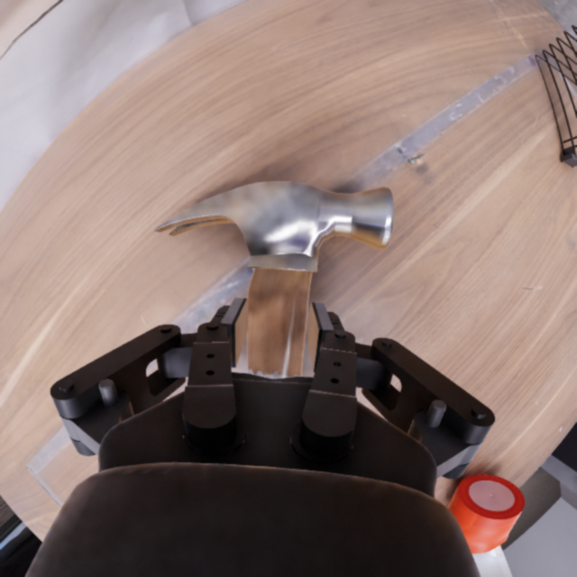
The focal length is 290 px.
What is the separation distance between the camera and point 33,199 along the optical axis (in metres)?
0.222

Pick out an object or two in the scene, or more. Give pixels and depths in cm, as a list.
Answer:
- hammer (313, 215): 16.4 cm
- black wire rack (571, 160): 21.3 cm

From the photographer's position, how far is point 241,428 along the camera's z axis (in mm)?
62

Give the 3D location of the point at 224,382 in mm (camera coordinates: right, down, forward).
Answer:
(-17, 25, 72)

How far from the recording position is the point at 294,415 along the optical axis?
7.0 centimetres

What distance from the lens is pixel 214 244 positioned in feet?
0.751

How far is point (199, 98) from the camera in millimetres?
222

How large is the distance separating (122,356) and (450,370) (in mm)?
267

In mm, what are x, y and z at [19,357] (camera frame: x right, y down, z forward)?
(-319, 82, 229)

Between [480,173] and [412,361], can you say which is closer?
[412,361]

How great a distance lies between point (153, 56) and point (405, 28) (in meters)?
0.289

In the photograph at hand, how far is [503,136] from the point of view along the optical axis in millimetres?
229

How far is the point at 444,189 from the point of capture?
0.230 m

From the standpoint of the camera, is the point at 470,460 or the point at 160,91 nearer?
the point at 470,460

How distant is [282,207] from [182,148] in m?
0.135

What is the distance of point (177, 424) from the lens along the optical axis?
0.062m

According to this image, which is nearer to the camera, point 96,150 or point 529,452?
point 96,150

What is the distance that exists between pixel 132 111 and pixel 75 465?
1.334 feet
